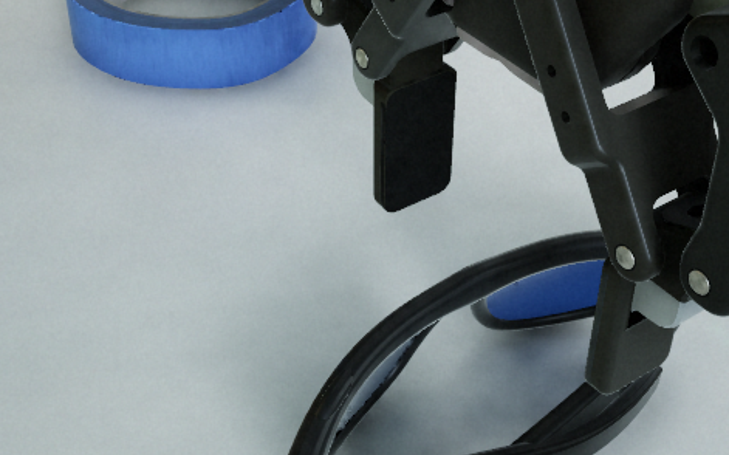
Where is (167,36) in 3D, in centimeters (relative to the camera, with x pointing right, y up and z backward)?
(-6.9, 6.8, -42.1)

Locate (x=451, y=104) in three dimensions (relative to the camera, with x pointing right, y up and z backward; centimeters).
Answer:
(2.2, 3.1, -29.8)

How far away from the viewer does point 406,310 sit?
281mm

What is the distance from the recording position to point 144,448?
0.978 ft

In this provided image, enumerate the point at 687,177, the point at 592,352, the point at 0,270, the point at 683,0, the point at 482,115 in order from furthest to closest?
the point at 482,115
the point at 0,270
the point at 592,352
the point at 687,177
the point at 683,0

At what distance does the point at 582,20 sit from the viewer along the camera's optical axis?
0.214 m

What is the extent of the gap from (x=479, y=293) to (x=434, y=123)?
45 mm

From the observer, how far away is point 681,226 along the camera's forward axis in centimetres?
21.8

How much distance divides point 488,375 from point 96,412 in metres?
0.104

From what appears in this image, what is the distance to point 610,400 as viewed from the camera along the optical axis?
0.934 ft

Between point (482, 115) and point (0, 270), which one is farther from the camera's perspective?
point (482, 115)

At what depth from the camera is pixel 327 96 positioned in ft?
1.422

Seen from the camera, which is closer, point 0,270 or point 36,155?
point 0,270

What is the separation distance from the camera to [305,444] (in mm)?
256

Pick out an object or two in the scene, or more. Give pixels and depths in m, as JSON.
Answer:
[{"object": "black sunglasses", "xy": [502, 302], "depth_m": 0.320}]

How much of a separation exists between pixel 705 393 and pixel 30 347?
7.31 inches

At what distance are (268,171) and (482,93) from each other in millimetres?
92

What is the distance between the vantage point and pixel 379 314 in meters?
0.339
